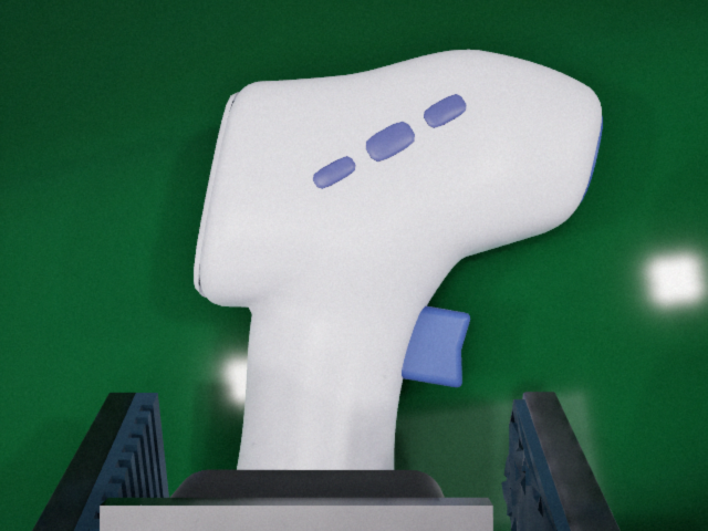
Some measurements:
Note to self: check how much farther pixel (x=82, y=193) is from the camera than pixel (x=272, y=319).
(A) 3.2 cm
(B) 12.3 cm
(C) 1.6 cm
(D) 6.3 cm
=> A
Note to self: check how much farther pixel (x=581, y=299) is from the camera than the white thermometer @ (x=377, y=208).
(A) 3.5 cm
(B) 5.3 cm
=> A
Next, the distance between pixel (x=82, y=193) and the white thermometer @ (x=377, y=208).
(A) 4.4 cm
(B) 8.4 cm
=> B
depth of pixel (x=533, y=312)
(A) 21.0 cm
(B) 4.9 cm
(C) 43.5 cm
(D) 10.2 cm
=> A
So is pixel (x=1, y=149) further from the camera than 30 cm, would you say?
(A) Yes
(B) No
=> B
